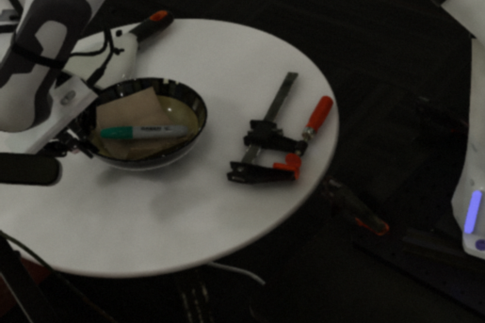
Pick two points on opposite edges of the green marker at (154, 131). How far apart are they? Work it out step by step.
Real span ≈ 8.5 cm
Endpoints: (133, 131), (188, 131)
Span in pixels = 188 − 133 = 55 px
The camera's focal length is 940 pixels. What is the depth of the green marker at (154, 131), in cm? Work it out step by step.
Distance from the camera = focal length × real span ÷ span in pixels = 940 × 8.5 ÷ 55 = 145.3 cm
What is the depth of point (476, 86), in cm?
102.8
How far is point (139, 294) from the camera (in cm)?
222.0
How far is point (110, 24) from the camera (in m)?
3.049
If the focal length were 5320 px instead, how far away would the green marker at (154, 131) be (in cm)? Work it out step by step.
Distance from the camera = focal length × real span ÷ span in pixels = 5320 × 8.5 ÷ 55 = 822.2 cm
